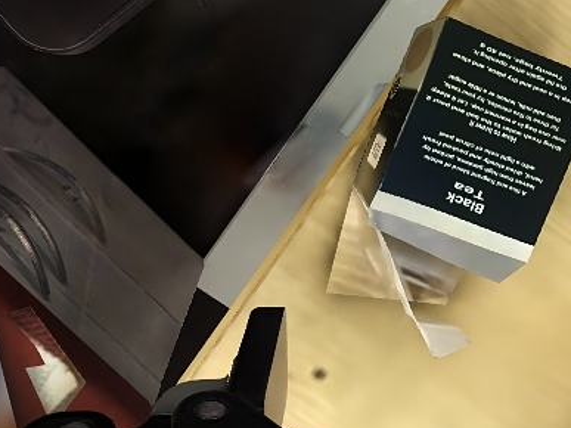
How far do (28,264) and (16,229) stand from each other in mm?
47

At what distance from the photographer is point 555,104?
0.27 m

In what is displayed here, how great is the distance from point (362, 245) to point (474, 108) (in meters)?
0.09

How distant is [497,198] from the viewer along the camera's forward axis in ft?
0.91

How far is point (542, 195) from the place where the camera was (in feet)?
0.91

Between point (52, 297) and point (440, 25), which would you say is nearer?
point (440, 25)

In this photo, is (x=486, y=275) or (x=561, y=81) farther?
(x=486, y=275)

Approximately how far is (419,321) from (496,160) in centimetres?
9.5

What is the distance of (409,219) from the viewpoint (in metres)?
0.28

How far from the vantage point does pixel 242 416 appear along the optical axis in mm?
108

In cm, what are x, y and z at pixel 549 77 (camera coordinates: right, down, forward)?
(10.2, -5.3, 26.9)

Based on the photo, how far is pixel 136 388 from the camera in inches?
23.73

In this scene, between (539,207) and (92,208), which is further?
(92,208)

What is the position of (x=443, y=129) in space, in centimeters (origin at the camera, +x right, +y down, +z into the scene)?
(6.0, -3.2, 27.1)

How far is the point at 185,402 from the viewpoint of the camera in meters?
0.11

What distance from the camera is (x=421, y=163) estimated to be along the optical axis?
27.4 cm

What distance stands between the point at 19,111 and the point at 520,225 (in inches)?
30.95
